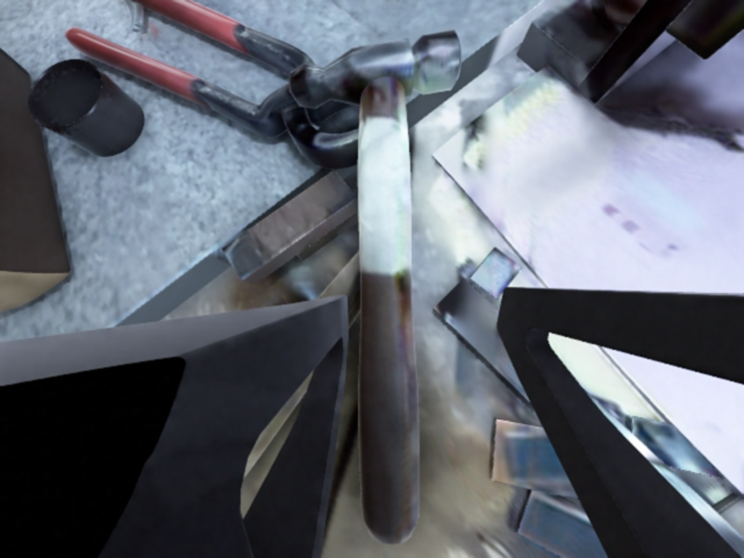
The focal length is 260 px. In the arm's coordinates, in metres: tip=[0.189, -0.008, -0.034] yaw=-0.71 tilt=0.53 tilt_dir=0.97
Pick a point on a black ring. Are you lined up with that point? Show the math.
Black ring: at (105, 122)
Where the gripper would land: (412, 315)
Error right in the image ≈ -0.164 m
Error up in the image ≈ 0.105 m
Image right, in the arm's axes = (cos(yaw), sin(yaw)) = (cos(-0.71), sin(-0.71)) = (0.758, -0.652)
Image up, in the arm's axes = (-sin(yaw), cos(yaw)) = (0.652, 0.758)
Move = error right × image right + error up × image up = -0.164 × (0.758, -0.652) + 0.105 × (0.652, 0.758) = (-0.056, 0.187) m
Goal = tip + move = (0.189, -0.008) + (-0.056, 0.187) = (0.133, 0.179) m
Length of the move = √((-0.056)² + 0.187²) = 0.195 m
Lined up (within 0.02 m)? 0.195 ≥ 0.02, so no
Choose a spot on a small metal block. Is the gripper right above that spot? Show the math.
Small metal block: at (264, 243)
Where the gripper would land: (412, 315)
Error right in the image ≈ -0.074 m
Error up in the image ≈ 0.038 m
Image right, in the arm's axes = (cos(yaw), sin(yaw)) = (cos(-0.71), sin(-0.71)) = (0.758, -0.652)
Image up, in the arm's axes = (-sin(yaw), cos(yaw)) = (0.652, 0.758)
Move = error right × image right + error up × image up = -0.074 × (0.758, -0.652) + 0.038 × (0.652, 0.758) = (-0.031, 0.077) m
Goal = tip + move = (0.189, -0.008) + (-0.031, 0.077) = (0.158, 0.069) m
Length of the move = √((-0.031)² + 0.077²) = 0.083 m
Lined up (within 0.02 m)? 0.083 ≥ 0.02, so no
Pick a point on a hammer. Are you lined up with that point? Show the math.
Hammer: at (384, 101)
Where the gripper would land: (412, 315)
Error right in the image ≈ -0.012 m
Error up in the image ≈ 0.090 m
Image right, in the arm's axes = (cos(yaw), sin(yaw)) = (cos(-0.71), sin(-0.71)) = (0.758, -0.652)
Image up, in the arm's axes = (-sin(yaw), cos(yaw)) = (0.652, 0.758)
Move = error right × image right + error up × image up = -0.012 × (0.758, -0.652) + 0.090 × (0.652, 0.758) = (0.050, 0.076) m
Goal = tip + move = (0.189, -0.008) + (0.050, 0.076) = (0.239, 0.068) m
Length of the move = √(0.050² + 0.076²) = 0.091 m
Lined up (within 0.02 m)? 0.091 ≥ 0.02, so no
